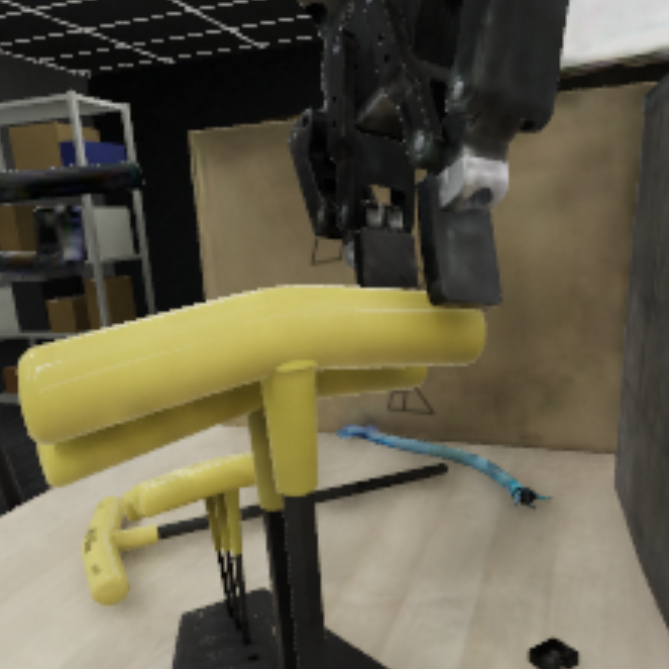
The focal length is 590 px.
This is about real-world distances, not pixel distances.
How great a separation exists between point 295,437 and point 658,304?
301 mm

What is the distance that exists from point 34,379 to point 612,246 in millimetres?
481

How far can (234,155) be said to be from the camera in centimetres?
61.3

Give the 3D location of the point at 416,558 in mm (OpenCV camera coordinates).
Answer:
(59, 156, 401)

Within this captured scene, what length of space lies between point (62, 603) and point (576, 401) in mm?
442

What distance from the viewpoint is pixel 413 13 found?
6.98 inches

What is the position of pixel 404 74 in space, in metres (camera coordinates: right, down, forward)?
(0.021, -0.073, 0.171)

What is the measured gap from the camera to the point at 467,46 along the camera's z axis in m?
0.150

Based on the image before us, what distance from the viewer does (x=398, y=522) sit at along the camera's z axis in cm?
45.1

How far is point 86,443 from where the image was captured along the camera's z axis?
0.508 feet

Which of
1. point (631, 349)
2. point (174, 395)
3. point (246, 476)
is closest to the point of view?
point (174, 395)

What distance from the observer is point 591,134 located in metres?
0.485

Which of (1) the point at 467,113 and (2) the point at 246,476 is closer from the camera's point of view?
(1) the point at 467,113

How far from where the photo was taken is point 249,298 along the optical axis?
156 millimetres

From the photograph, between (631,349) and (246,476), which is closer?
(246,476)

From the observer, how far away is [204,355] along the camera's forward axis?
148 mm

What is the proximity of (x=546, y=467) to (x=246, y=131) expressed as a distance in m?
0.431
